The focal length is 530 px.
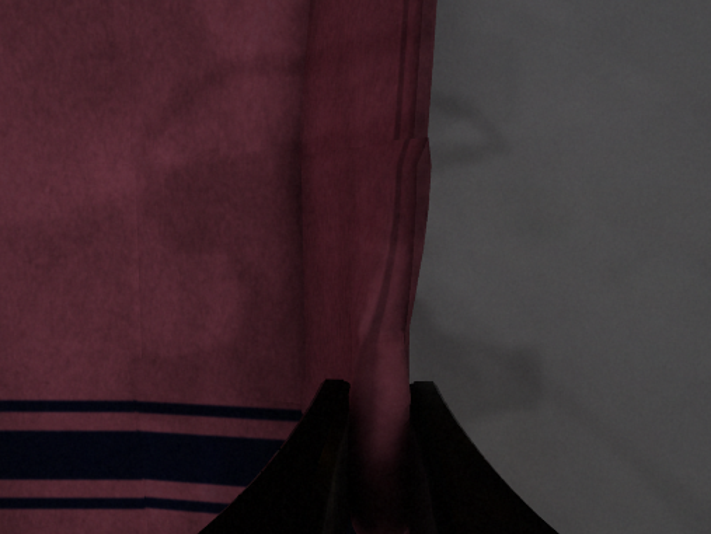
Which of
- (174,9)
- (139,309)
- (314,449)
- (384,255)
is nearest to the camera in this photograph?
(314,449)

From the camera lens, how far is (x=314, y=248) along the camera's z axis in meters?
0.165

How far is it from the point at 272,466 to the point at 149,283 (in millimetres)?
130

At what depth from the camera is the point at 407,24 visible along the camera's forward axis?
0.398 ft

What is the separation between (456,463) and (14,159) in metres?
0.187

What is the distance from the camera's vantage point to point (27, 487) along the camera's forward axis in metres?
0.210

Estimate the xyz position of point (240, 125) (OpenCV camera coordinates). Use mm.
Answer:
(-39, -48, 179)

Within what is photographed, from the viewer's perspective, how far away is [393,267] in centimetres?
11.7

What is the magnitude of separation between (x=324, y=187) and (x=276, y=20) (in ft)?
0.206

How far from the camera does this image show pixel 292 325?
0.597 ft

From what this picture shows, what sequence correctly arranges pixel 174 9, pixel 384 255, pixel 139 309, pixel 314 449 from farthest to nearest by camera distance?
pixel 139 309 > pixel 174 9 > pixel 384 255 > pixel 314 449

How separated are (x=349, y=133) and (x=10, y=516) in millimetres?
197

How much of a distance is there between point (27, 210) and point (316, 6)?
0.126 metres

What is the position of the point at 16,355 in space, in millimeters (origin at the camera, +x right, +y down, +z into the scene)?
(-125, 32, 202)

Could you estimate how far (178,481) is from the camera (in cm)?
20.5

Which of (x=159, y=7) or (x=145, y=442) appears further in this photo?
(x=145, y=442)

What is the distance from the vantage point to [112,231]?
0.194 m

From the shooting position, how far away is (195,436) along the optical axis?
0.657 feet

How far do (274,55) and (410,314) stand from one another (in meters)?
0.108

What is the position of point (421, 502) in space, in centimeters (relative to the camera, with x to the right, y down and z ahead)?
(1.1, 3.9, 9.0)

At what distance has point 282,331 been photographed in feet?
0.602

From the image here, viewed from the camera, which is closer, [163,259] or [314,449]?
[314,449]
